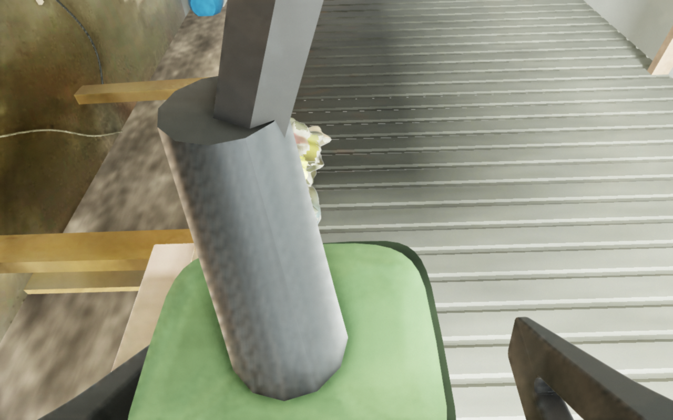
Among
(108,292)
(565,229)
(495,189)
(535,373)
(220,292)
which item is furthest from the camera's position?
(495,189)

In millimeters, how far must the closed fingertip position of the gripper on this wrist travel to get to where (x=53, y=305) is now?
1457

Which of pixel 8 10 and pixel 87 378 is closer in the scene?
pixel 87 378

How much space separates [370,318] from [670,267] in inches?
75.81

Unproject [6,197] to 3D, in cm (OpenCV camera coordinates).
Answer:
(-97.4, -3.8, 121.3)

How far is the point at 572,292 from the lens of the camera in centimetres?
146.2

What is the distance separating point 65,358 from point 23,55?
3.095 ft

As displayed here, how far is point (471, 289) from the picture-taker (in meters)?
1.482

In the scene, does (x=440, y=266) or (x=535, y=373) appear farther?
(x=440, y=266)

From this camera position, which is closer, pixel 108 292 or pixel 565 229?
pixel 108 292

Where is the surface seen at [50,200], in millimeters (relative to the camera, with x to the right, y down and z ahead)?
(-973, -33, 1399)

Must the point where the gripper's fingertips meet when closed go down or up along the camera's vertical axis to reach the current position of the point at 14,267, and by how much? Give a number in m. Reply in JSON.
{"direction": "down", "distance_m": 0.092}

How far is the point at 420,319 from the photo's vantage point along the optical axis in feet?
0.209

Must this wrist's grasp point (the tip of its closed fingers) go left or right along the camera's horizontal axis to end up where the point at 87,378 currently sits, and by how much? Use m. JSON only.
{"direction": "left", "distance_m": 0.668}

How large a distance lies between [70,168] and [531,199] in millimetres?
1847

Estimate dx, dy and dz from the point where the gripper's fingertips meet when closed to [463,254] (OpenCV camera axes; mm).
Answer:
(487, 137, 1475)

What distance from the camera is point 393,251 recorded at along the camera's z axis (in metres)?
0.074

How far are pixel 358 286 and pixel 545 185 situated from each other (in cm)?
200.5

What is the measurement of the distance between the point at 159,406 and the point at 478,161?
2048 mm

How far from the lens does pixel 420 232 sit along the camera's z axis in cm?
166.7

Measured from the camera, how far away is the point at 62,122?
4.842 ft

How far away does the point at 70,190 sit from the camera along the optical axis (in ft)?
4.948

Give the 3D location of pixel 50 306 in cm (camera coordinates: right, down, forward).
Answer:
(-87.2, 29.5, 125.3)

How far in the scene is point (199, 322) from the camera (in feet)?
0.209

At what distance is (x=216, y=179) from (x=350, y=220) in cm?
169.4

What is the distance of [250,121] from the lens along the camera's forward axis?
0.029 metres

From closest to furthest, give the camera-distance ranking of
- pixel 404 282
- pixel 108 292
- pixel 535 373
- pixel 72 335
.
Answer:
1. pixel 404 282
2. pixel 535 373
3. pixel 72 335
4. pixel 108 292
